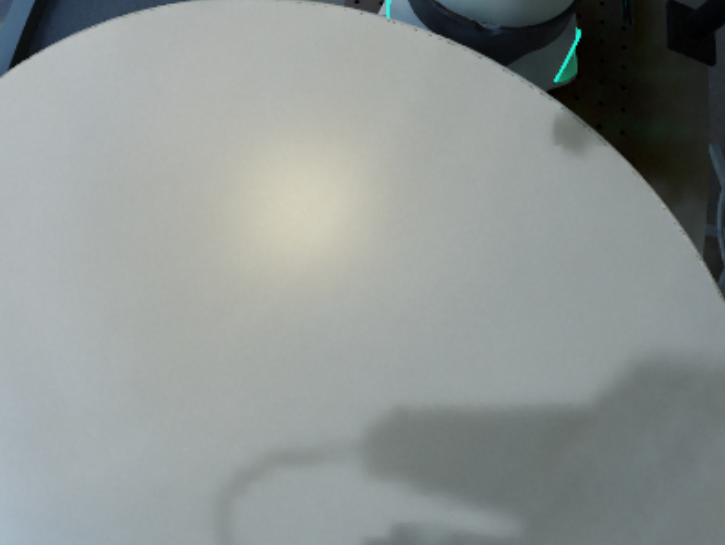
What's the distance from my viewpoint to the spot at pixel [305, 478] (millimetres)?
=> Close to 256 mm.
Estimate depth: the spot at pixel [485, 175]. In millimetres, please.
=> About 252 mm from the camera.
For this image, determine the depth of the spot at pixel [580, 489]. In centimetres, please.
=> 24.3 cm or so.
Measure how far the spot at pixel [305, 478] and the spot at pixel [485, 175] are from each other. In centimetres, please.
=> 19.4 cm
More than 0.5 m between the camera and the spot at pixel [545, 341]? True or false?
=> False.
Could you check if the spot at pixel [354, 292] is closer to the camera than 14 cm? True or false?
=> False.
